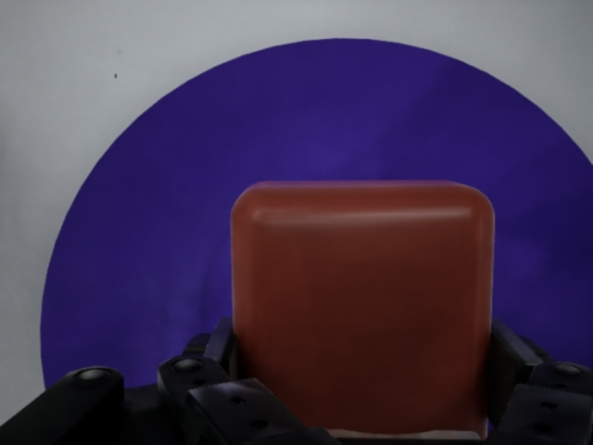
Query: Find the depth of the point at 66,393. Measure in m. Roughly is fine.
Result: Somewhere near 0.11 m.
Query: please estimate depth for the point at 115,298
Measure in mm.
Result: 225 mm.
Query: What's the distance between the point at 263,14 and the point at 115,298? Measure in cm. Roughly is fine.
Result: The distance is about 12 cm.
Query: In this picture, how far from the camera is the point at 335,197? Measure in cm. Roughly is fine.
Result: 15 cm or so.
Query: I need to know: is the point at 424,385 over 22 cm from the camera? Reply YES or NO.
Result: NO
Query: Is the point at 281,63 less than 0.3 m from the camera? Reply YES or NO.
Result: YES
